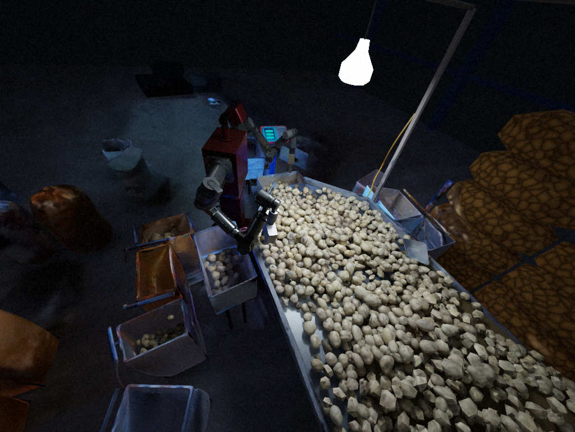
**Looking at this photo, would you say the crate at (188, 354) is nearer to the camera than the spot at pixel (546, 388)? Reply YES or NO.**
NO.

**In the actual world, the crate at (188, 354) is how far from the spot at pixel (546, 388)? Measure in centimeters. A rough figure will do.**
156 centimeters.

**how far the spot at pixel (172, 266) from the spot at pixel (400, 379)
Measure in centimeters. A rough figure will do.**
119 centimeters.

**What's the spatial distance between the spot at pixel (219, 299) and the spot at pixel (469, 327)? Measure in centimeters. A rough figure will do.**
111 centimeters.

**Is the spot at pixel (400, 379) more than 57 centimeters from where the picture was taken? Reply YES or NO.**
YES.

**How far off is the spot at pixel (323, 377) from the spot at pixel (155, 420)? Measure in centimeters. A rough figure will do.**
94 centimeters.

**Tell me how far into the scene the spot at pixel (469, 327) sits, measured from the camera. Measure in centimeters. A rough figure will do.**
88 centimeters.

